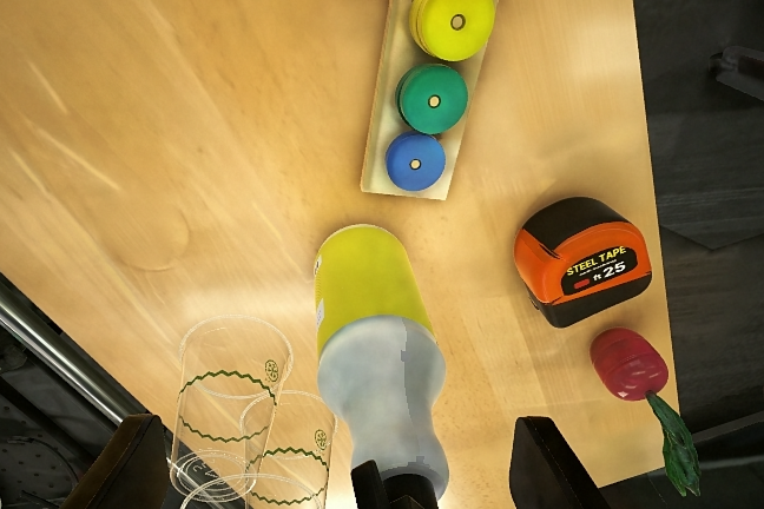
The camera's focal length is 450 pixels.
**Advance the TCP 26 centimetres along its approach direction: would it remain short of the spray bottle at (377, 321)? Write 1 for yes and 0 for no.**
0

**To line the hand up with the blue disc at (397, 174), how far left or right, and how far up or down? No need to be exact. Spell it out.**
three centimetres right, then four centimetres up

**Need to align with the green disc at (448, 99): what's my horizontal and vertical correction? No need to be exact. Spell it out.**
six centimetres right, then eight centimetres up

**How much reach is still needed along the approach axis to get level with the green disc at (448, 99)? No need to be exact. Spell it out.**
seventeen centimetres

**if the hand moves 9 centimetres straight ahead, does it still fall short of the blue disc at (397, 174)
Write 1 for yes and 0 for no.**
1

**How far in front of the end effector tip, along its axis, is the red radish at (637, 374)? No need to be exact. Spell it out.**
twenty-one centimetres

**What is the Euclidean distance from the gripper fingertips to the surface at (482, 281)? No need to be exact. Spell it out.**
twenty-seven centimetres

